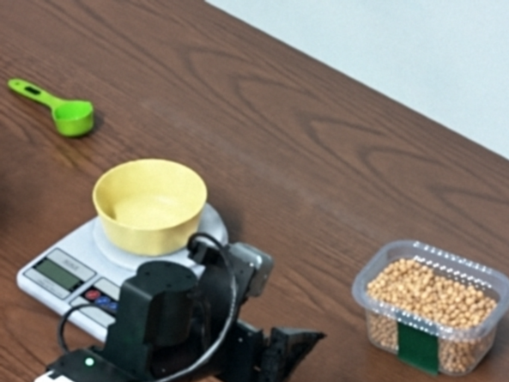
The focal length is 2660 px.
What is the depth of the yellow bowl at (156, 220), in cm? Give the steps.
Actual size ≈ 11.4 cm
Edges: (96, 207), (203, 207)
Size in pixels = 203 − 96 = 107 px
Distance from the camera = focal length × actual size / size in pixels = 2660 × 11.4 / 107 = 283.4 cm
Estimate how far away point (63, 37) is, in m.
3.210
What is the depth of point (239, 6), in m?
3.239
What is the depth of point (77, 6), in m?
3.262
